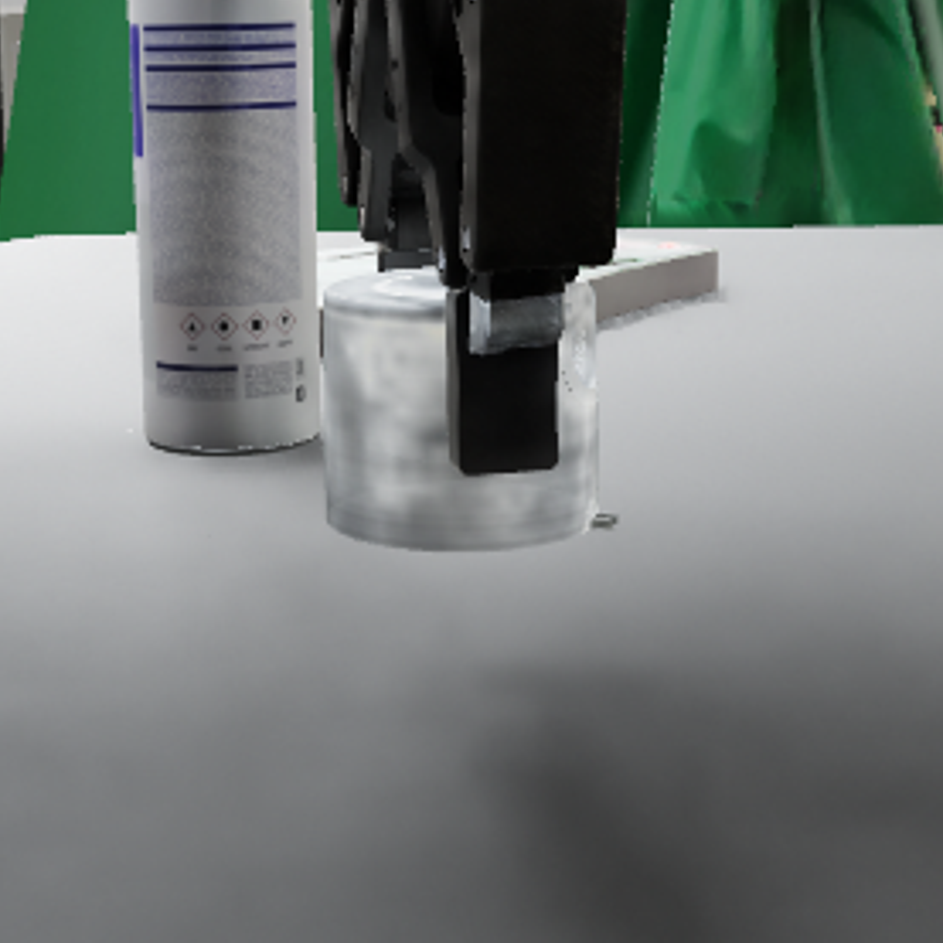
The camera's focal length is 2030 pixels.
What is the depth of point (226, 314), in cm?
65.8
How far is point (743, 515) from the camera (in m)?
0.578
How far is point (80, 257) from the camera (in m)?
1.198
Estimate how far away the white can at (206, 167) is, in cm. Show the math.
Physical size ~ 5.9 cm
Endpoints: (136, 170), (316, 163)
Size in pixels = sqrt((316 - 136)**2 + (170 - 163)**2) = 180 px
Distance from the camera = focal length * physical size / size in pixels = 2030 * 5.9 / 180 = 66.5 cm
